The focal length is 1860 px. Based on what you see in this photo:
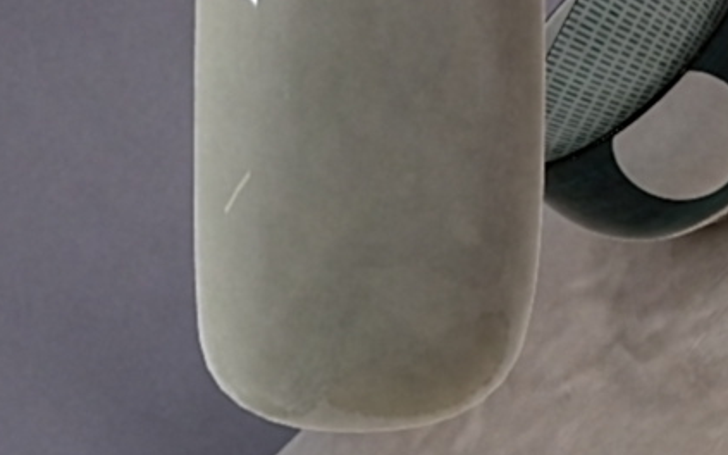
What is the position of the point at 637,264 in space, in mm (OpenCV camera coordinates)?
(91, 12, 615)

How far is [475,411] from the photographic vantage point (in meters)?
0.634

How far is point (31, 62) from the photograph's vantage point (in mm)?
721

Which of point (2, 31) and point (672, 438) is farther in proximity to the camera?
point (2, 31)

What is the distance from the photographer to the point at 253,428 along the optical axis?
2.605 ft

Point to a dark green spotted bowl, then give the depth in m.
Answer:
(713, 116), 0.537 m

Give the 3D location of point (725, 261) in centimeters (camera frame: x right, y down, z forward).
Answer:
(11.3, 1.0, 57.4)

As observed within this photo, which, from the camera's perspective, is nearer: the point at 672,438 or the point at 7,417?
the point at 672,438

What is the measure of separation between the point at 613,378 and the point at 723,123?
3.62 inches

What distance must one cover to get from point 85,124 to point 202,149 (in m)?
0.658

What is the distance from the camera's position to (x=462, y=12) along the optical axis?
8.0 centimetres

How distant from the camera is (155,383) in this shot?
2.560 ft

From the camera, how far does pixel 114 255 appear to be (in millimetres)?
756

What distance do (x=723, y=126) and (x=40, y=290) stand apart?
0.326m

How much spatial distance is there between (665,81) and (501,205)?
0.460 meters

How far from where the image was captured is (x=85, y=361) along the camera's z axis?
2.534 ft

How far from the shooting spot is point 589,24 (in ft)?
1.718

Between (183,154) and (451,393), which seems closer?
(451,393)
